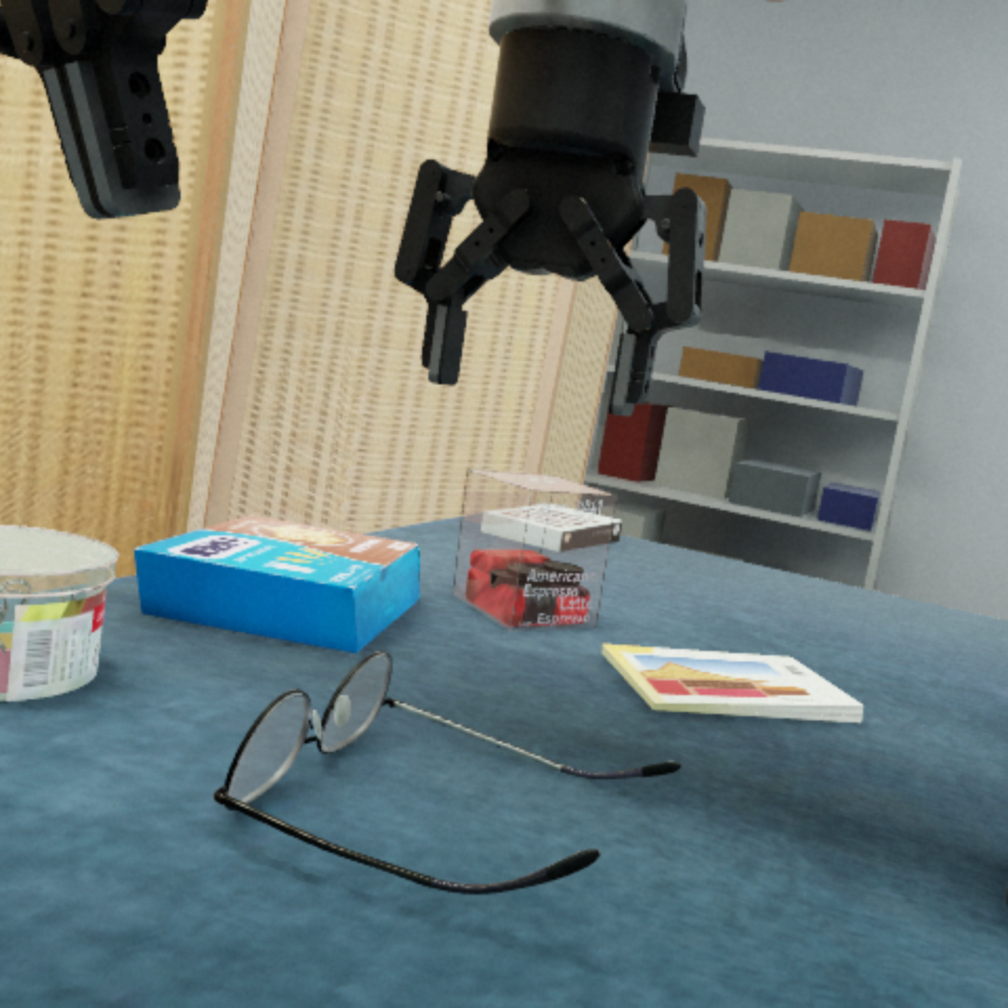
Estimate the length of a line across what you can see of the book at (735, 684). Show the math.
True span ≈ 14.8 cm
Endpoints: (624, 676), (844, 692)
Apparent span = √((844 - 624)² + (692 - 676)²) = 221 px
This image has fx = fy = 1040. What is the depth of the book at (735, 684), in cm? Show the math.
Distance from the camera = focal length × true span / apparent span = 1040 × 14.8 / 221 = 69.6 cm
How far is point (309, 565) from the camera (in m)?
0.652
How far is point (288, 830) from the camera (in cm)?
37.2
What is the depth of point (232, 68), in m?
0.913
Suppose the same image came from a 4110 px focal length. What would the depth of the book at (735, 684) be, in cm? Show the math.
Distance from the camera = focal length × true span / apparent span = 4110 × 14.8 / 221 = 275.2 cm
